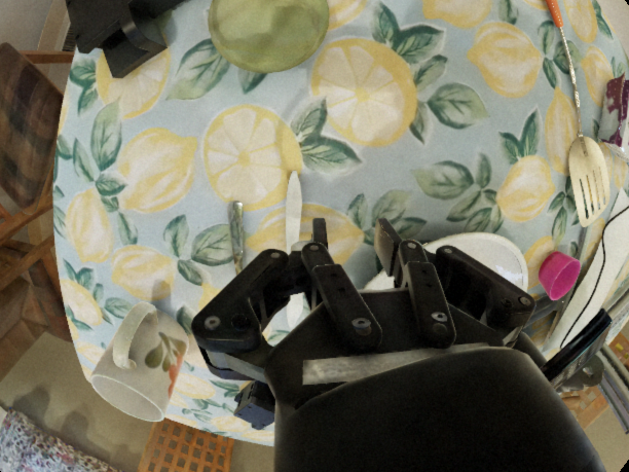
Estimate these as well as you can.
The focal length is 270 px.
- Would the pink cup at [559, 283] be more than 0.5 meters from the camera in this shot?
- nope
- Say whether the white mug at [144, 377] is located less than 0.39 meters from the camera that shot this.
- yep
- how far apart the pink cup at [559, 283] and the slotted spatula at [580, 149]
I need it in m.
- 0.170 meters
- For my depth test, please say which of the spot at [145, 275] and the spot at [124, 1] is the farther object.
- the spot at [145, 275]
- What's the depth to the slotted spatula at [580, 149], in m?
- 0.176 meters
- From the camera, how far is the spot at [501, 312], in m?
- 0.083 meters
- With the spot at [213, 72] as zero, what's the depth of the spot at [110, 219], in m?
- 0.045 meters
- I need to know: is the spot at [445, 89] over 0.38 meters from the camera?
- nope
